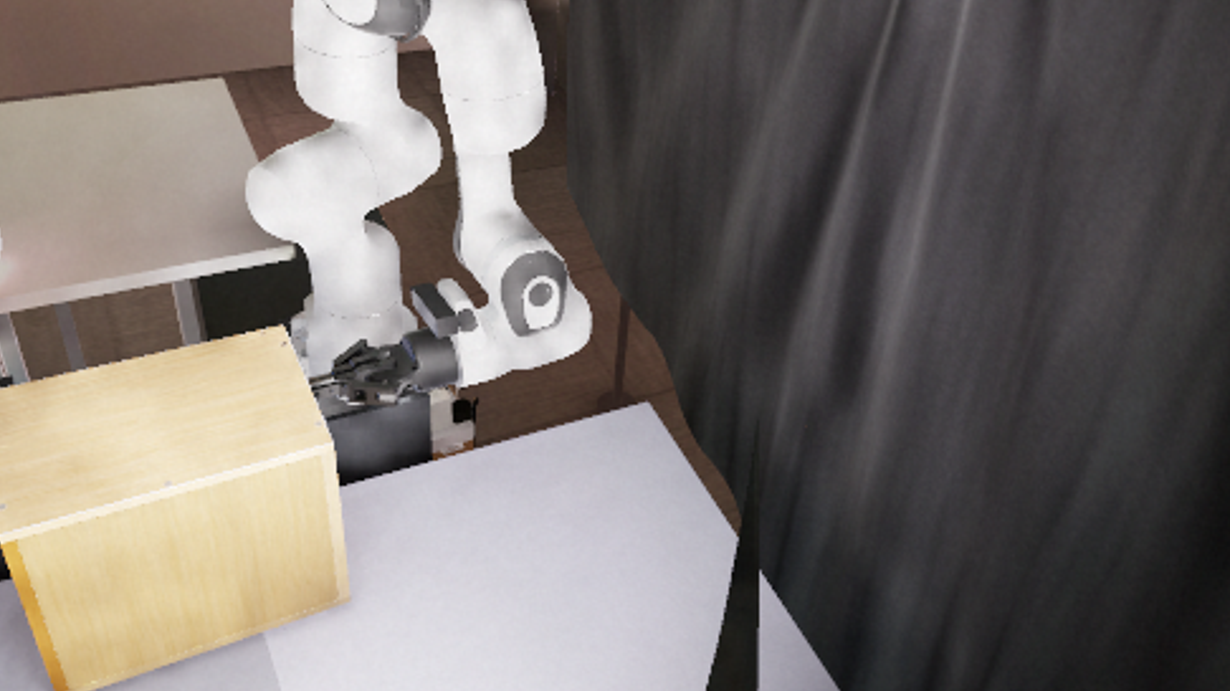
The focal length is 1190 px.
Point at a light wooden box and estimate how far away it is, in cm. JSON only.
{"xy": [137, 525], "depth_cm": 115.7}
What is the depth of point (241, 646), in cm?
131.6
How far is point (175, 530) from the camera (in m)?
1.185
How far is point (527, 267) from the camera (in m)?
1.401
